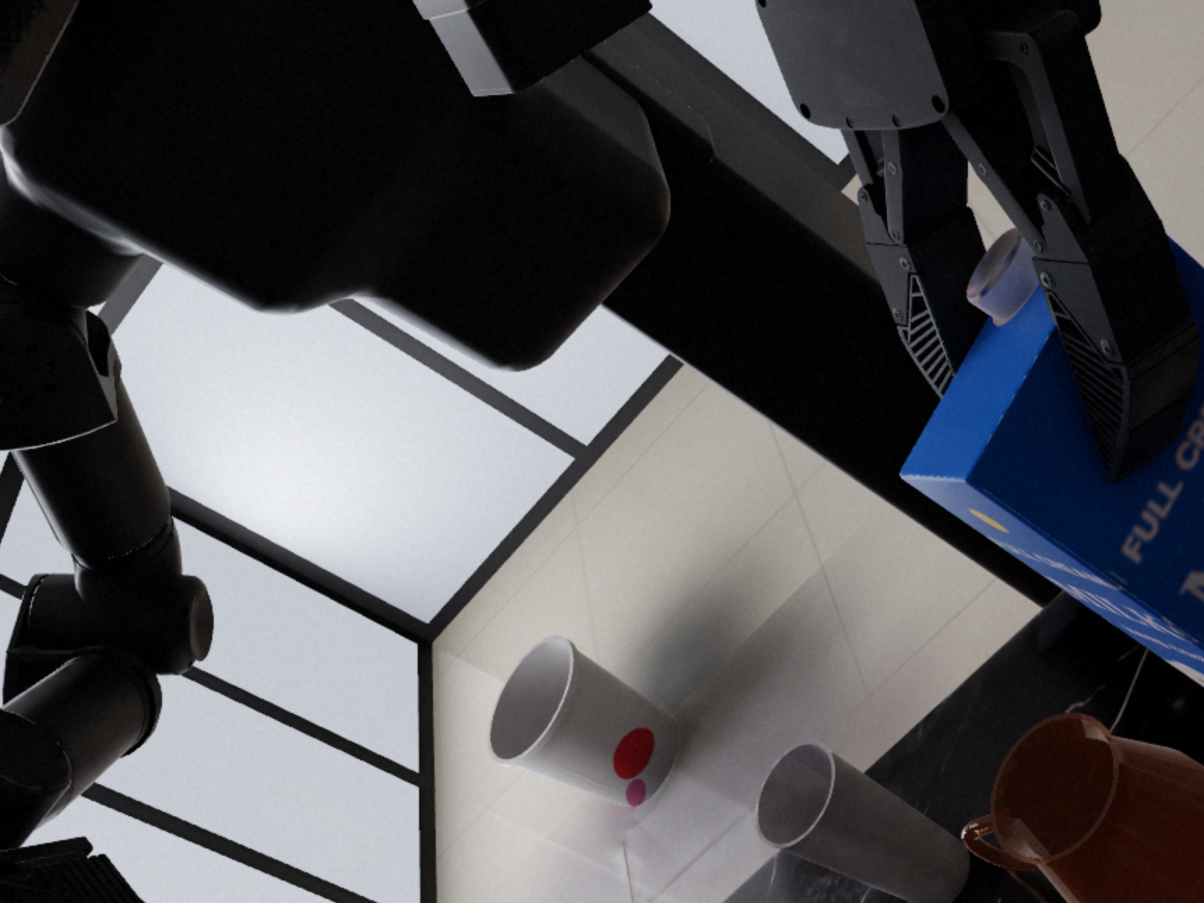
<question>Could you tell me whether the cup seen at (837, 808) would fit into a gap 10 centimetres wide? Answer in JSON.</question>
<answer>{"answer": true}</answer>
<question>What's the distance to the cup seen at (837, 808) from the camera position? Measure in centimetres. Answer in JSON.</question>
<answer>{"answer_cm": 89.6}</answer>
<question>How long is it, the cup seen at (837, 808)? Measure in centimetres. Answer in JSON.</question>
<answer>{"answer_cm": 13.7}</answer>
